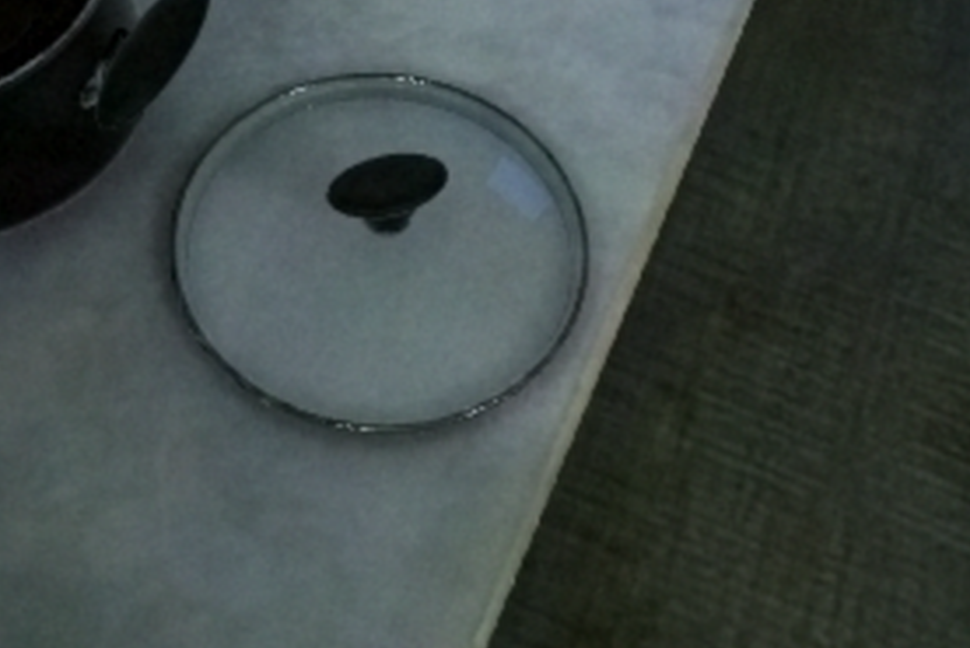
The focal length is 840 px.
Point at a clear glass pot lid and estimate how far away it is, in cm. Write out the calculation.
Pixel: (432, 215)
Opposite edges: (168, 253), (588, 253)
Size in the image = 588 − 168 = 420 px
Physical size ≈ 23.1 cm
Distance from the camera = focal length × physical size / size in the image = 840 × 23.1 / 420 = 46.2 cm
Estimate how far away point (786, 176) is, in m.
1.120
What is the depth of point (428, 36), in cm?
56.4
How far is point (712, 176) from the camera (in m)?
1.106
